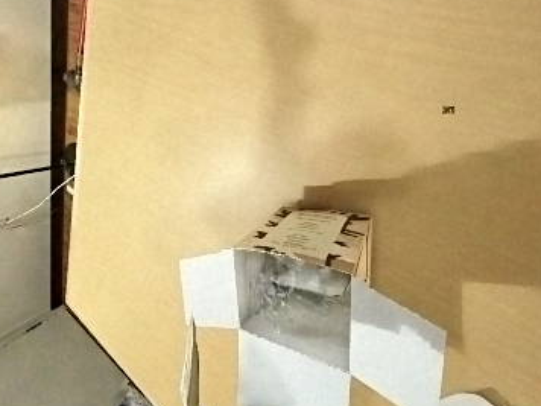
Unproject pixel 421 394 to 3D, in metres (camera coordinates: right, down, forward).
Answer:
(0.068, 0.096, 0.180)

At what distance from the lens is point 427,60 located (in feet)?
0.772

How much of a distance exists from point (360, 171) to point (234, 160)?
0.123m

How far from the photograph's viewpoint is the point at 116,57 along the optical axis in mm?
325

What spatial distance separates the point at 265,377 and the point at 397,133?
21.7 cm

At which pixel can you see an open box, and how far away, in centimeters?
(277,391), 23.2 centimeters

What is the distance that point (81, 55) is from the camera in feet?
4.007

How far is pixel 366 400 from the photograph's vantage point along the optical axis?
0.342 metres

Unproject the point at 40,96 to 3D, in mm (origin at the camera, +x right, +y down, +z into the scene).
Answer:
(-1379, -641, 1308)

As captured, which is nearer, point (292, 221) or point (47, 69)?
point (292, 221)

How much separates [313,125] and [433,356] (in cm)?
18.3

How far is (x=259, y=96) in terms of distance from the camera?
0.922ft

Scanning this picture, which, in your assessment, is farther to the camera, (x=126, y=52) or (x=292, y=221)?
(x=126, y=52)

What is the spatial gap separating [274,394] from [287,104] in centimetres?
24.3

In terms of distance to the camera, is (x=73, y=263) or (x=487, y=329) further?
(x=73, y=263)

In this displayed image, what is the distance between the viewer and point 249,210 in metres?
0.324

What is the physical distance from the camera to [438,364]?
0.560 ft

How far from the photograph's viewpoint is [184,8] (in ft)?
0.907
